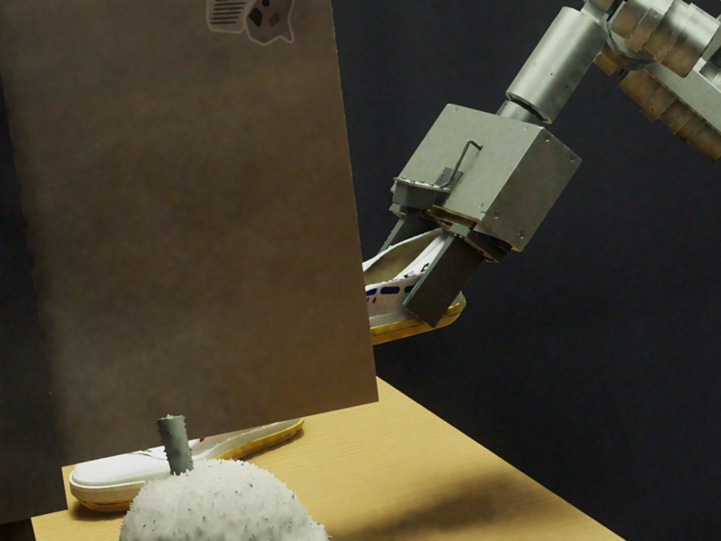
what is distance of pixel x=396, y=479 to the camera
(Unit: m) Pixel x=396, y=479 sits about 2.01 m away.
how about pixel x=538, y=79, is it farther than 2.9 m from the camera no
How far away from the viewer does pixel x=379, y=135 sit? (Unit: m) Close to 2.94 m.
